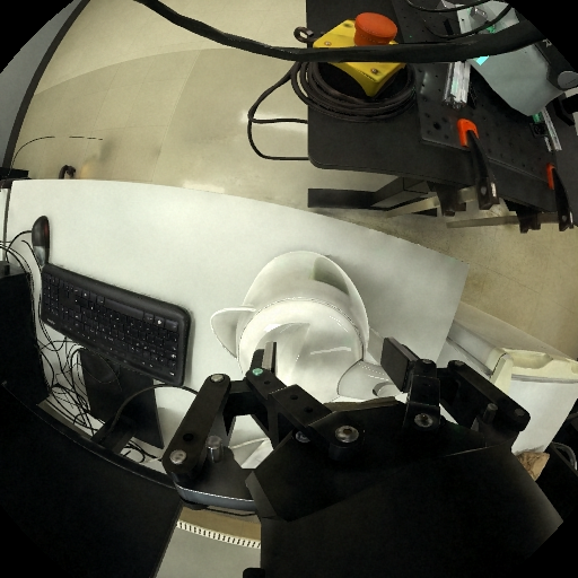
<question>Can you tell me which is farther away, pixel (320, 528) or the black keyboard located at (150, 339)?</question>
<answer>black keyboard located at (150, 339)</answer>
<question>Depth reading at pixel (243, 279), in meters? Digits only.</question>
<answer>0.393</answer>
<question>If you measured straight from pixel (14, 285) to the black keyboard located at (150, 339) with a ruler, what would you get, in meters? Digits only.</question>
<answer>0.484</answer>
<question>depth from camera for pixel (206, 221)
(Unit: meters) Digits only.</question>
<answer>0.378</answer>
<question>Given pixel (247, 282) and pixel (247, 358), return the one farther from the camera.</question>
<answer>pixel (247, 282)</answer>
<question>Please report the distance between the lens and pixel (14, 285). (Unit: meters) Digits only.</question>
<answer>0.363</answer>
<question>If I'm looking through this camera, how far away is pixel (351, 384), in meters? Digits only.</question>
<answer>0.189</answer>
